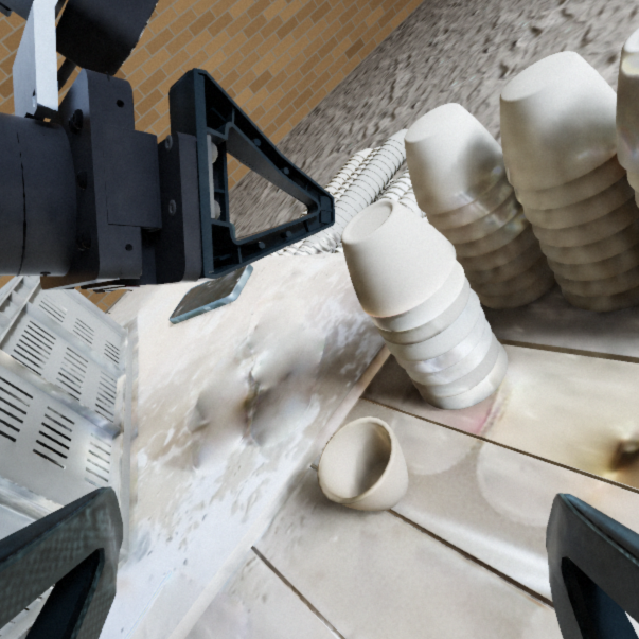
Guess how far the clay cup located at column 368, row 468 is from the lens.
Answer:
32.1 cm
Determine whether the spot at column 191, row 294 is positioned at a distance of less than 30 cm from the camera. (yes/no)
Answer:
no
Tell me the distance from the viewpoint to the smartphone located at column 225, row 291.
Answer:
69.2 cm
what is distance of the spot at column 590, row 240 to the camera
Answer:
26.4 cm
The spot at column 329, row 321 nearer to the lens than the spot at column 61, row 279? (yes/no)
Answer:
no
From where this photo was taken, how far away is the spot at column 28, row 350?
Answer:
54.6 cm
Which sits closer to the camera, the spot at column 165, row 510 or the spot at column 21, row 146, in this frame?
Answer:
the spot at column 21, row 146
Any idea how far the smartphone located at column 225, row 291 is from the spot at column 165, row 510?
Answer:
34.5 cm
